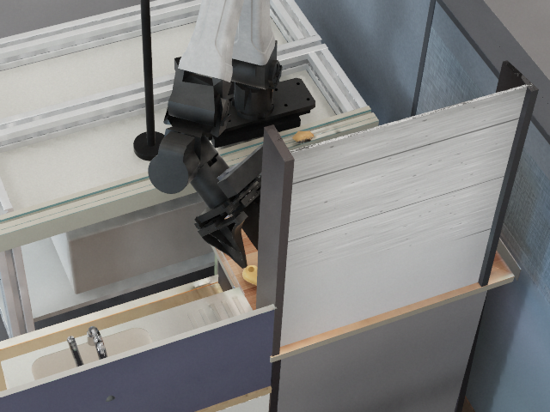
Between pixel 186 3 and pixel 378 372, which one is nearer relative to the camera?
pixel 378 372

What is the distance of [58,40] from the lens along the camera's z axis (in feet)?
7.156

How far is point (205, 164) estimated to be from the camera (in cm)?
170.7

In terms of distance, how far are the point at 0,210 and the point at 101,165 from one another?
19.3 centimetres

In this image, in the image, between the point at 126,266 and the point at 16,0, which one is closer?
the point at 126,266

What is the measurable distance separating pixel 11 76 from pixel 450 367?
35.30 inches

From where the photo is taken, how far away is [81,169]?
2.029 m

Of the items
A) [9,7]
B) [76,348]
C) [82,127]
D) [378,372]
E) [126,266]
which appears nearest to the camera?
[76,348]

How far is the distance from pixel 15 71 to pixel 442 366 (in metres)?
0.889

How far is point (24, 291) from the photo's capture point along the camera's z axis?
205.5cm

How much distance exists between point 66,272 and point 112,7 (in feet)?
3.290

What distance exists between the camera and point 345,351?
1814mm

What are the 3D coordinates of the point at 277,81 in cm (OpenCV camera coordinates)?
(0.3, -19.4, 195.6)

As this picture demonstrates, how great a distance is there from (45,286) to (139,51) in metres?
0.450

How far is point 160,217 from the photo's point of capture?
2159mm

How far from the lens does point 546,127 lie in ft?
5.734

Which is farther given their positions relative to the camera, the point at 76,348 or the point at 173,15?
the point at 173,15

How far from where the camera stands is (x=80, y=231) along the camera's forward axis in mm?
2118

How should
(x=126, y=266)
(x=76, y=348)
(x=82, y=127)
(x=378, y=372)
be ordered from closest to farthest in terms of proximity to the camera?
1. (x=76, y=348)
2. (x=378, y=372)
3. (x=82, y=127)
4. (x=126, y=266)

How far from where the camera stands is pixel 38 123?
80.30 inches

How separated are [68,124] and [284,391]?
597mm

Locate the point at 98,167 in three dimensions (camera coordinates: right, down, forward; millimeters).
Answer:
(-287, -62, 2033)

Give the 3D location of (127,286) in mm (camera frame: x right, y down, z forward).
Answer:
(-263, 143, 2235)
